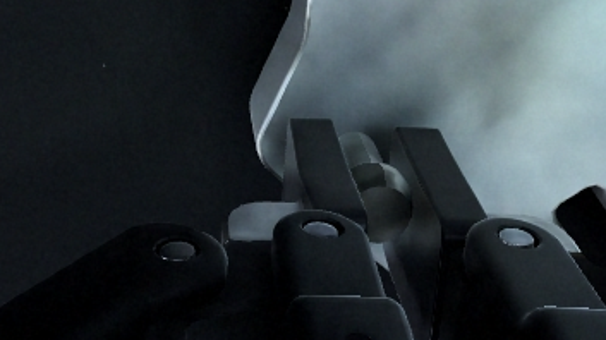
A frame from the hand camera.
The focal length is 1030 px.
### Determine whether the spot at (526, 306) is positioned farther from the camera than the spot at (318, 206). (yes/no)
no

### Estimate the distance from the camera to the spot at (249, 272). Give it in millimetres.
129 mm

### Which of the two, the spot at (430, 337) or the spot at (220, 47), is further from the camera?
the spot at (220, 47)

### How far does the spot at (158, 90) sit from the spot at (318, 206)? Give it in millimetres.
67 mm

